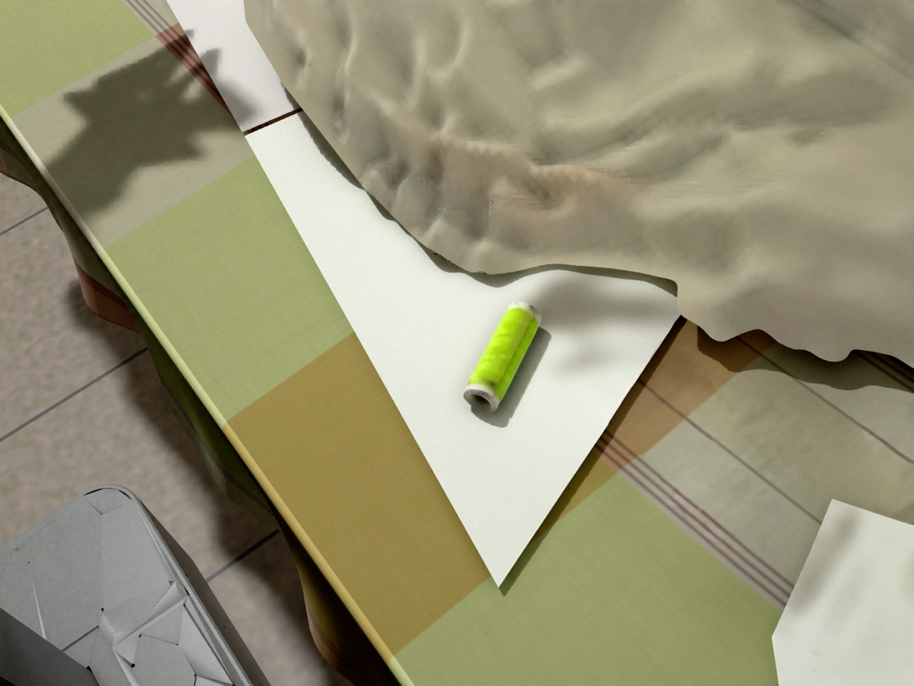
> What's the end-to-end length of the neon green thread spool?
approx. 67 millimeters
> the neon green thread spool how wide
approx. 21 millimeters
